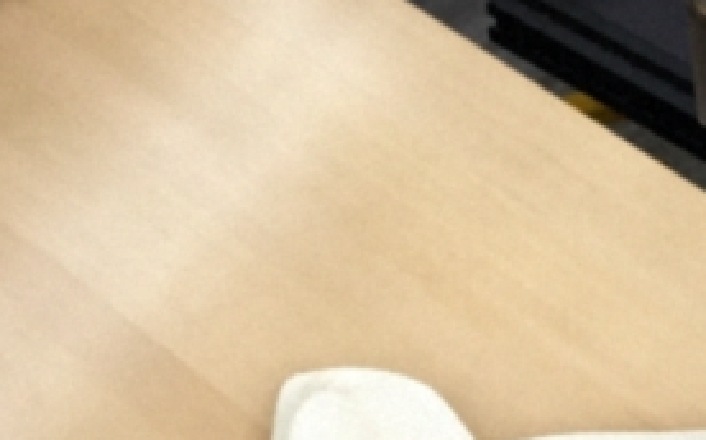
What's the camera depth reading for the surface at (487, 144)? The image puts the surface at (487, 144) at a depth of 92.5 cm.
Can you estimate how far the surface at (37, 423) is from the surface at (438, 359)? Going straight from the surface at (438, 359) to the surface at (37, 423) covers 14.1 cm.
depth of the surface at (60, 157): Along the camera's viewing axis, the surface at (60, 157) is 93.9 cm out.
